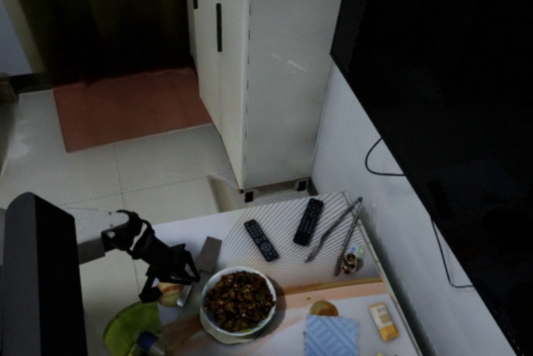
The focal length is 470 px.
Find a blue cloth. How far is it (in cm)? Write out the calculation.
Location: (332, 339)
Edges: (304, 341), (356, 343)
Size in the image = sqrt((356 - 304)**2 + (343 - 341)**2) = 52 px
Real size ~ 12.8 cm
Distance = focal length * real size / size in the image = 470 * 12.8 / 52 = 115.7 cm
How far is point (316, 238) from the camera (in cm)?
132.3
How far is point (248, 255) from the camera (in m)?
1.270
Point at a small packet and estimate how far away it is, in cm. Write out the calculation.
Location: (385, 329)
Edges: (376, 304), (392, 337)
Size in the image = sqrt((392 - 376)**2 + (337 - 304)**2) = 37 px
Real size ~ 9.1 cm
Distance = focal length * real size / size in the image = 470 * 9.1 / 37 = 115.6 cm
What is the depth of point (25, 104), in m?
2.322
